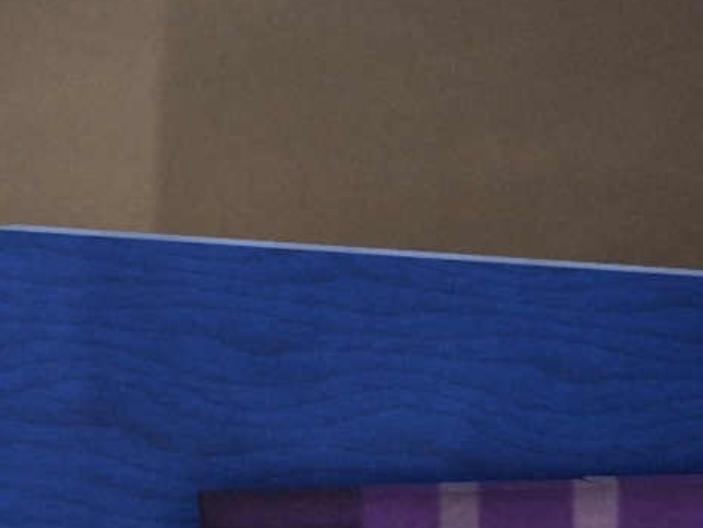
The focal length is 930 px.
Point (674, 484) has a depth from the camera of 0.18 metres.
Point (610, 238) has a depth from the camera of 0.28 metres.
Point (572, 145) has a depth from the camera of 0.28 metres.
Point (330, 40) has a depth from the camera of 0.28 metres.
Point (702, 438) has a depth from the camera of 0.19 metres.
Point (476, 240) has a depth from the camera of 0.28 metres.
